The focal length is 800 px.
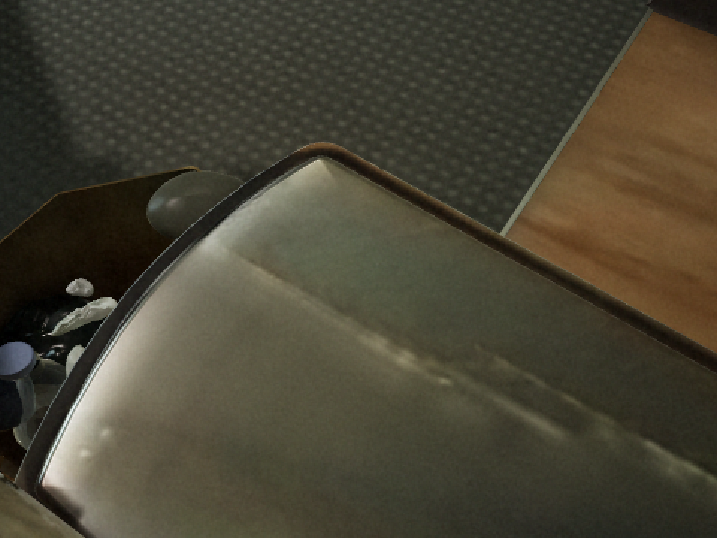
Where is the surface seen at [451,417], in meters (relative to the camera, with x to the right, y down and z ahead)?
(0.043, 0.069, 0.369)

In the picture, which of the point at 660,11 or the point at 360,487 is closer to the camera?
the point at 360,487

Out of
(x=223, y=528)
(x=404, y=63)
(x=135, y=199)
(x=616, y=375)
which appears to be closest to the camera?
(x=223, y=528)

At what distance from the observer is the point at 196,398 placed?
37.8 centimetres

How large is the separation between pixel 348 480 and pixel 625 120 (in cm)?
106.8

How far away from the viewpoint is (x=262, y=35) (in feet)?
4.572

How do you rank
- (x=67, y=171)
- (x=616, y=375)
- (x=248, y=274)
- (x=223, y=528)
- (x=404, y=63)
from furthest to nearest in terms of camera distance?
(x=404, y=63) > (x=67, y=171) > (x=248, y=274) > (x=616, y=375) > (x=223, y=528)

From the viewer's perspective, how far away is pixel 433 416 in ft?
1.213

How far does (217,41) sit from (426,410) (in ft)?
3.787

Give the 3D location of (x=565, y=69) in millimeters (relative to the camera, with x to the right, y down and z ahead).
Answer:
(343, -331, 1333)

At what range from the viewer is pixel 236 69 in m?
1.357

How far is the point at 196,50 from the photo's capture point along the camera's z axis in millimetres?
1382

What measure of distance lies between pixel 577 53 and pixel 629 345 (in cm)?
107.0

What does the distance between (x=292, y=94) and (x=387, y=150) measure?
7.75 inches

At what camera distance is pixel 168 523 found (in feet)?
1.151

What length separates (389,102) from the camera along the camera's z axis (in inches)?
51.65

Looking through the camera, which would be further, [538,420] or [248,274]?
[248,274]

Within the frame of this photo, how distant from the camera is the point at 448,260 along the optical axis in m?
0.410

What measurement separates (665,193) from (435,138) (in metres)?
0.357

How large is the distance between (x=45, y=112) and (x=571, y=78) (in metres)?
0.878

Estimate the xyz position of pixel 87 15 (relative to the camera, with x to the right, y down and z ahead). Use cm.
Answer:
(-49.2, -45.9, 143.1)

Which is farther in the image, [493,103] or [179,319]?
[493,103]

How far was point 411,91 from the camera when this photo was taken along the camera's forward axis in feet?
4.334
